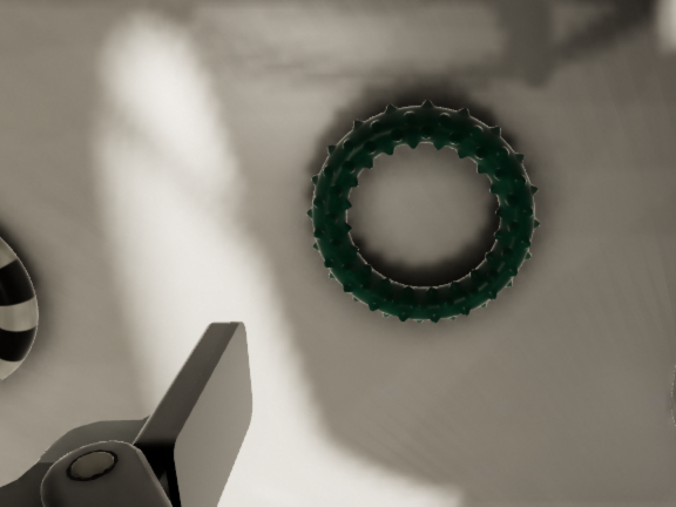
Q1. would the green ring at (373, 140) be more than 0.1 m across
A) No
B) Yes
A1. A

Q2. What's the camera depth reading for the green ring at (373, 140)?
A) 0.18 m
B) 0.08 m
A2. A

